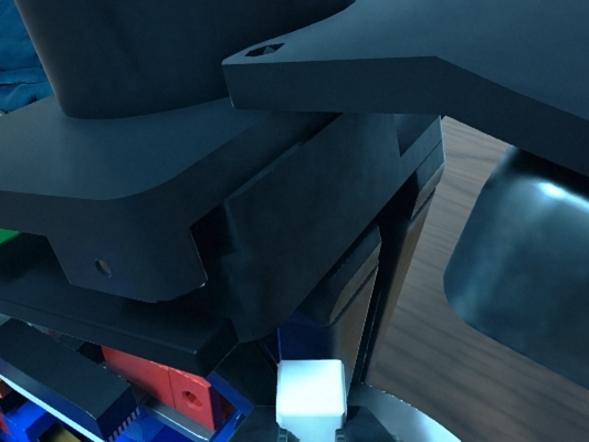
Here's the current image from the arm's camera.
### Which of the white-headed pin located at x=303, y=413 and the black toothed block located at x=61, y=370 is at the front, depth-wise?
white-headed pin

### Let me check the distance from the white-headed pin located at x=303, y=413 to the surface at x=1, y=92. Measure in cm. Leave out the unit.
45.4

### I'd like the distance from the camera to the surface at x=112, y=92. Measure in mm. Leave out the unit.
85

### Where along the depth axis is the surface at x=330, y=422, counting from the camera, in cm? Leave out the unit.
8.1

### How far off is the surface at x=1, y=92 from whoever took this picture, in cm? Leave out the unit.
45.1

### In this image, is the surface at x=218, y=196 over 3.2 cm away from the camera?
Yes.

